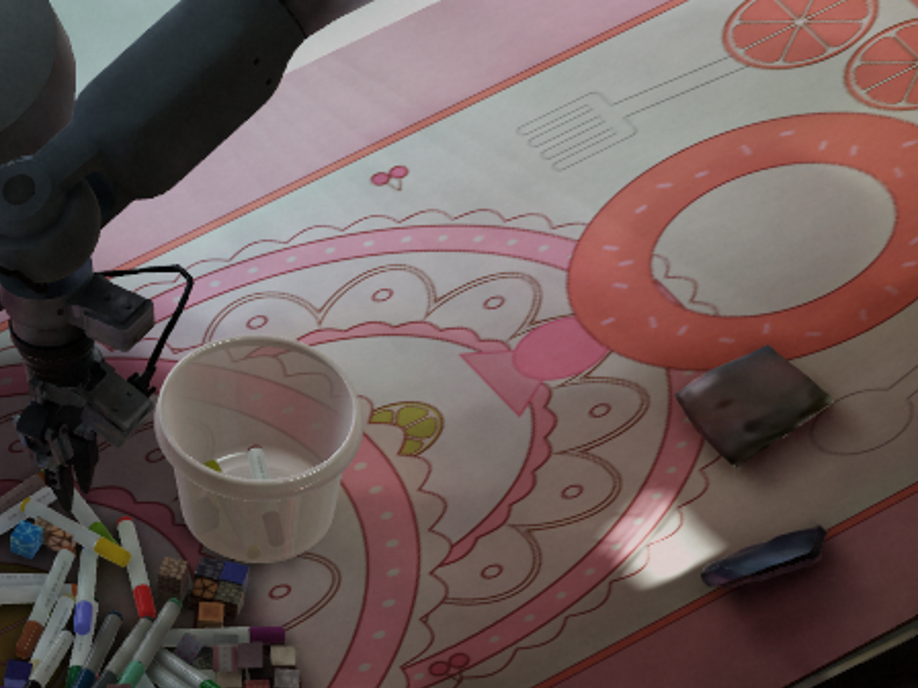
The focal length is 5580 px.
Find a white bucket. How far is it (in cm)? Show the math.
Position in the image: (265, 517)
Edge pixels: (229, 337), (303, 552)
Span in pixels = sqrt((303 - 229)^2 + (552 - 337)^2) = 227 px
Actual span: about 18.5 cm
Distance from the camera = focal length * actual span / span in pixels = 5580 * 18.5 / 227 = 454.8 cm
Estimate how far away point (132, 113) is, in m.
4.25
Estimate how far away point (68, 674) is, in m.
4.45
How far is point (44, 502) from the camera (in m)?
4.57
